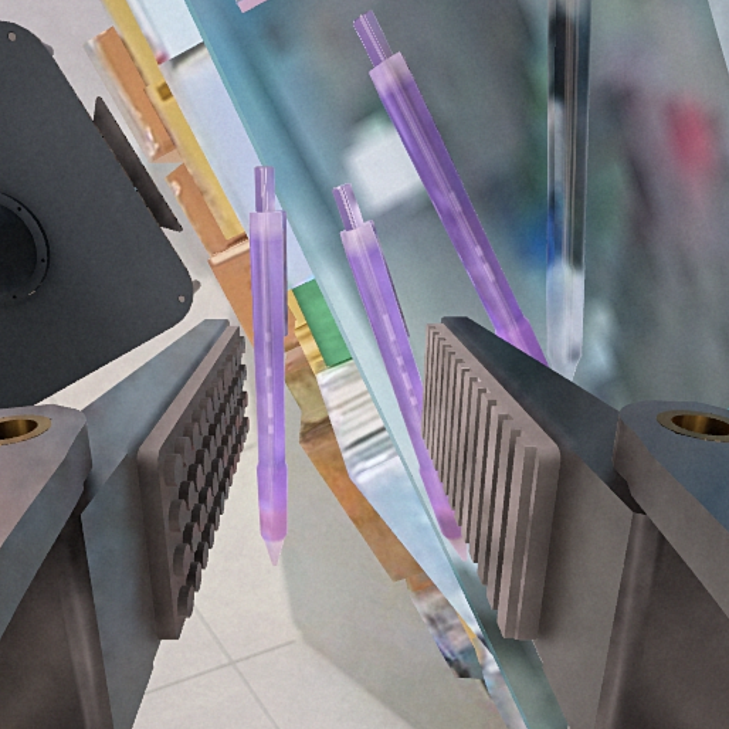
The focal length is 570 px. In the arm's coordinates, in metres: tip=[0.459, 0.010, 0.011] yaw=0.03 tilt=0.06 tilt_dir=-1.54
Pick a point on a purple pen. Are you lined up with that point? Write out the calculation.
Purple pen: pixel (400, 376)
Going straight down, the gripper lands at: (329, 285)
Gap right in the image ~ 0.023 m
Gap up in the image ~ -0.029 m
Image right, in the arm's axes = (cos(yaw), sin(yaw)) = (cos(0.03), sin(0.03)) = (1.000, 0.030)
Image up, in the arm's axes = (-sin(yaw), cos(yaw)) = (-0.030, 1.000)
Move = gap right * image right + gap up * image up = 0.023 * (1.000, 0.030) + (-0.029) * (-0.030, 1.000) = (0.024, -0.028) m
New position = tip + move = (0.459, 0.010) + (0.024, -0.028) = (0.483, -0.018) m
Length of the move = sqrt(0.024**2 + (-0.028)**2) = 0.037 m
Lined up (within 0.02 m)? 0.037 >= 0.02, so no
